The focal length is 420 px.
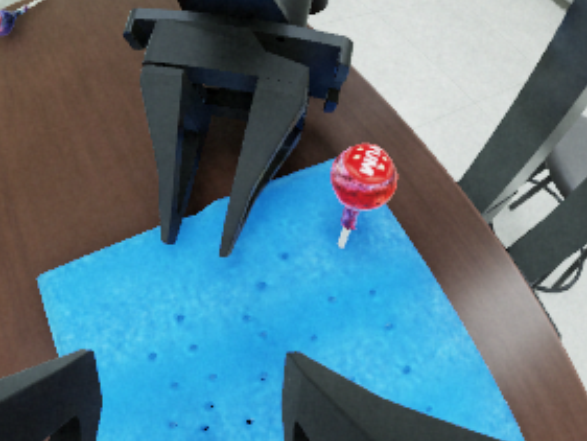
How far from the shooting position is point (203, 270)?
0.623 feet

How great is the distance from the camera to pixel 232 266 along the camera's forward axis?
19.3cm

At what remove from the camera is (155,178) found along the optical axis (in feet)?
0.764

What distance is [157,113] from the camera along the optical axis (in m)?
0.164

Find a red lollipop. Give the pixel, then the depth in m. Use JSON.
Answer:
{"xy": [374, 184], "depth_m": 0.150}

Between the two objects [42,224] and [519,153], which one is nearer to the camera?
[42,224]

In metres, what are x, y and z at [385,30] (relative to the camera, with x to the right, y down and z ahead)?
(0.403, -0.783, 1.597)

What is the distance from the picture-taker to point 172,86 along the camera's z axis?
16.0 cm

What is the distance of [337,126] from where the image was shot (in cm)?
27.0

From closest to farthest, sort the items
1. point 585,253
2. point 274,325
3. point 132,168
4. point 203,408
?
1. point 203,408
2. point 274,325
3. point 132,168
4. point 585,253

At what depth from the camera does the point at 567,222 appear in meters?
0.337

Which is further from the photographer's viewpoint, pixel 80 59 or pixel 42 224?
pixel 80 59

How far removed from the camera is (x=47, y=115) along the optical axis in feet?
0.819

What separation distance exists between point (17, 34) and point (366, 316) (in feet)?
1.219

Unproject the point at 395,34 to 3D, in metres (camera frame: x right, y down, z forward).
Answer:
(0.444, -0.764, 1.592)

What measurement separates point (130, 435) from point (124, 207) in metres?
0.125

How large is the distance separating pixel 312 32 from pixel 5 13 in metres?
0.304

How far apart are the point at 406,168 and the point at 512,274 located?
0.309ft
